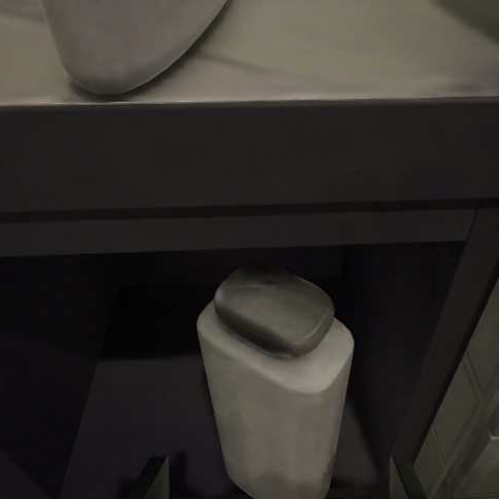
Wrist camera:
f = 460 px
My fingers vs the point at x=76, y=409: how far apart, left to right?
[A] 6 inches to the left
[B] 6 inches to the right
[A]

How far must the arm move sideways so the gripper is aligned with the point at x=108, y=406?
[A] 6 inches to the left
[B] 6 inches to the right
[A]

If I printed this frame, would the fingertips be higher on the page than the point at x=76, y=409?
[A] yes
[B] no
[B]

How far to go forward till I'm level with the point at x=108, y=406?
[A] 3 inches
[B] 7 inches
[B]

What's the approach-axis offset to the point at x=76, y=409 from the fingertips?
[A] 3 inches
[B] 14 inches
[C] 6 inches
[C]

